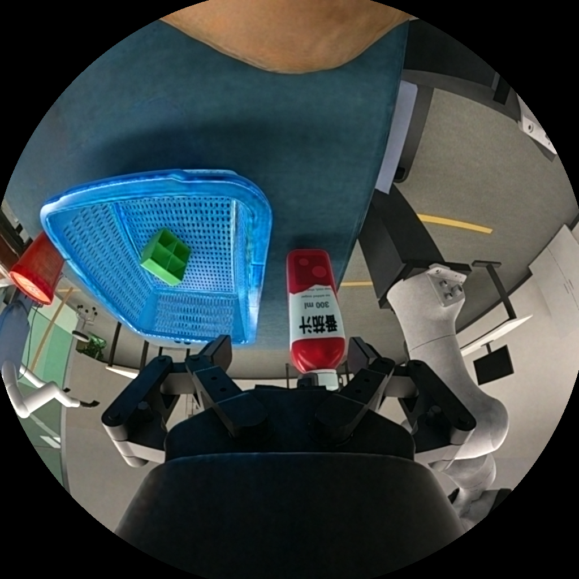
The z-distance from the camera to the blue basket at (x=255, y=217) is 6 inches.
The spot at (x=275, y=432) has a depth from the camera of 2 inches.
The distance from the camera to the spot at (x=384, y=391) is 4 inches.
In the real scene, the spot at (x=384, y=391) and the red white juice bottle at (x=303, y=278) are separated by 7 inches, point to point.
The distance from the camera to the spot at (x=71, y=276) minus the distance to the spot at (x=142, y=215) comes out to 4 inches.
